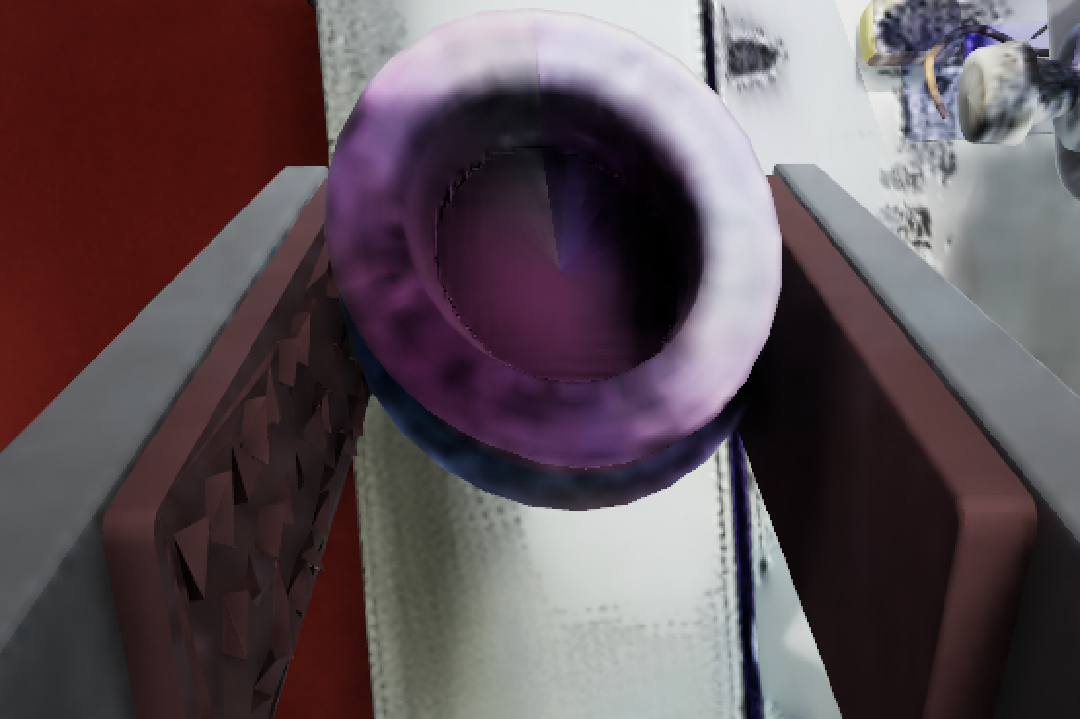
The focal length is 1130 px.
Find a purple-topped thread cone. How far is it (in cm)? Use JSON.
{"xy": [572, 285], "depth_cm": 6.9}
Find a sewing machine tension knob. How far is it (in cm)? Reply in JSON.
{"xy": [995, 92], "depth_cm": 20.0}
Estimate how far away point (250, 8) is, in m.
0.700
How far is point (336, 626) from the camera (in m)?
0.714
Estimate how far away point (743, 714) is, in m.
0.311
